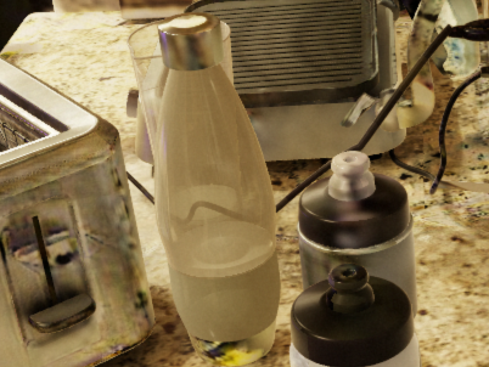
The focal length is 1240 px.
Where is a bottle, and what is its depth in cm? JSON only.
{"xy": [229, 195], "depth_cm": 89.6}
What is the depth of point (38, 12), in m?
1.720
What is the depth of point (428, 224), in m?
1.162
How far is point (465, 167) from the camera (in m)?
1.256
